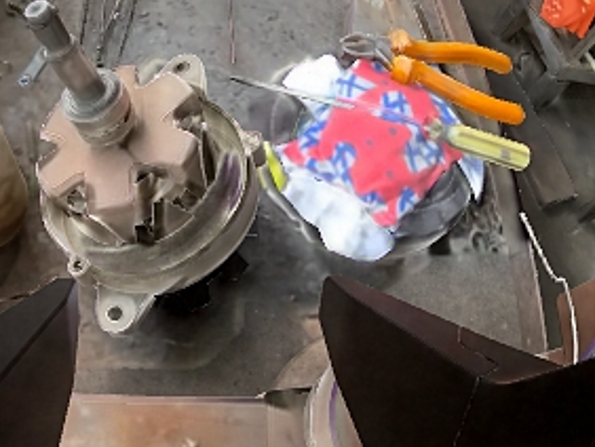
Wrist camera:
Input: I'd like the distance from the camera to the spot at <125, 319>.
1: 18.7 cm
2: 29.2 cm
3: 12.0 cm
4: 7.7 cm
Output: 2
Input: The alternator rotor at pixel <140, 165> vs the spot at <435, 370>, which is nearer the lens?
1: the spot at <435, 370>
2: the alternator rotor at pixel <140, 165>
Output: 1
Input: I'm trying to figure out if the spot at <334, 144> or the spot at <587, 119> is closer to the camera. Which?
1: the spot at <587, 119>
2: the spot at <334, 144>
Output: 2
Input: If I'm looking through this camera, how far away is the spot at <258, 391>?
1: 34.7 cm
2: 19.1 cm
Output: 1
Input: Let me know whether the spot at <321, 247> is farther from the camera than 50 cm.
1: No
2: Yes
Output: 1
